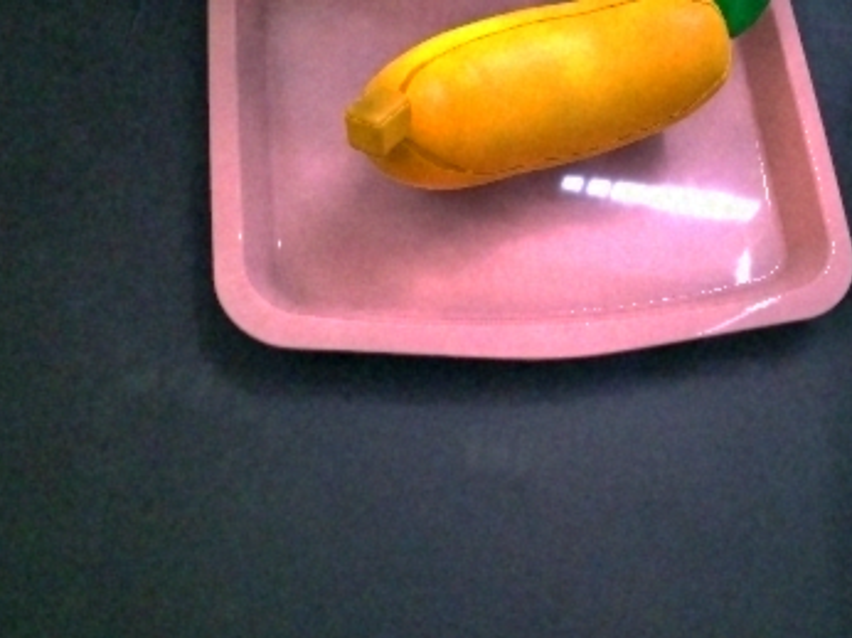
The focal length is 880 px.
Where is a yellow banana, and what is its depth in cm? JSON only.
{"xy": [651, 50], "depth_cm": 19.3}
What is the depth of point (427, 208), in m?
0.212
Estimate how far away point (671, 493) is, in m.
0.196
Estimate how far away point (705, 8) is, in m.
0.196
